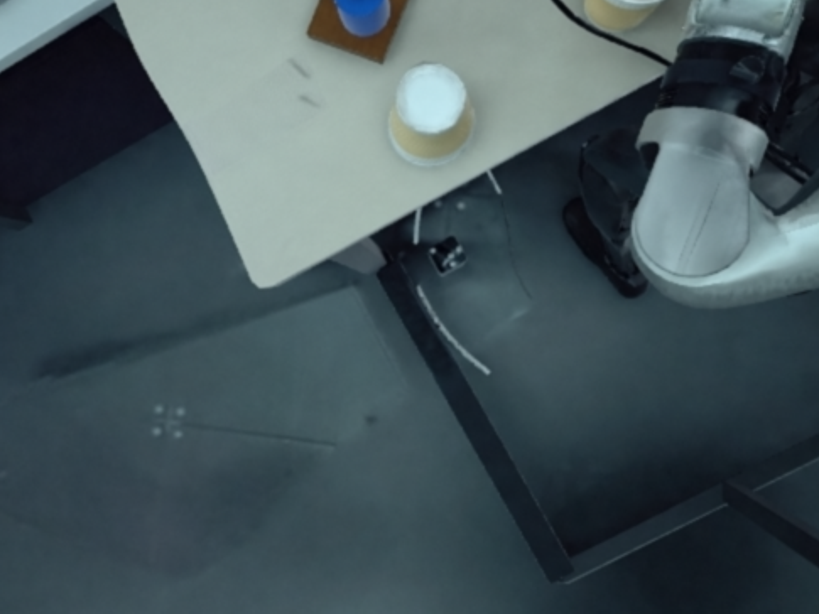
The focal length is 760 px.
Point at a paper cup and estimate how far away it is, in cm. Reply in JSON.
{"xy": [433, 135], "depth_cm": 56.0}
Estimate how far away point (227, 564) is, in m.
1.43
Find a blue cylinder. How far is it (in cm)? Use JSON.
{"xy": [368, 14], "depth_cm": 51.4}
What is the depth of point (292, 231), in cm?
65.0
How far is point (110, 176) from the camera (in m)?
1.48
